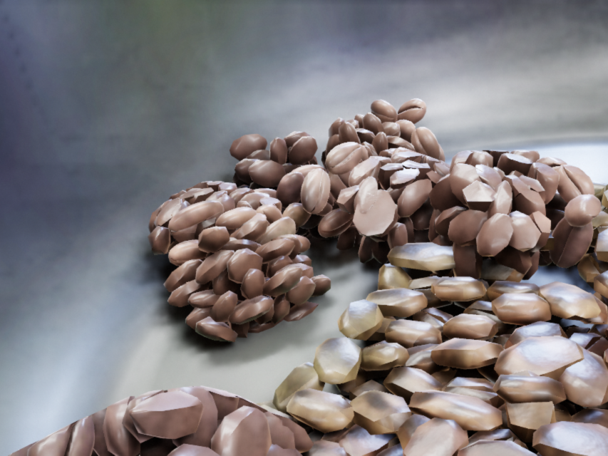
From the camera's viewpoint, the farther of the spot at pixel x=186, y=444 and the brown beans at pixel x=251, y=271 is the brown beans at pixel x=251, y=271.
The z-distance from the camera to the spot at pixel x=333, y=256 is 16.2 centimeters.
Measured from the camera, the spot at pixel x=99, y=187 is 16.0 centimeters away.
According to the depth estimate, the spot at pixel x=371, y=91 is 21.1 centimeters from the camera.
